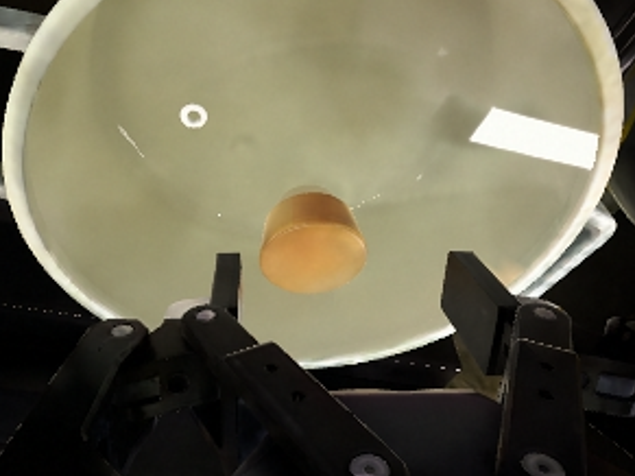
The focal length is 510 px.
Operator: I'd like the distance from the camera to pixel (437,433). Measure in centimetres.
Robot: 9.1 cm
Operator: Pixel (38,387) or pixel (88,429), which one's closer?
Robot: pixel (88,429)
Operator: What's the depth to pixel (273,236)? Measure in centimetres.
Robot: 19.6 cm
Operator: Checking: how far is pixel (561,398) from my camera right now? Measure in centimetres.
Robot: 9.2 cm
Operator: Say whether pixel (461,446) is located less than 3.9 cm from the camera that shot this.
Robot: no
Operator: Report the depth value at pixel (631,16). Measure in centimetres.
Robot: 30.5 cm
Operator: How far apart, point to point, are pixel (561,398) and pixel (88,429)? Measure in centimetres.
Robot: 8.1 cm
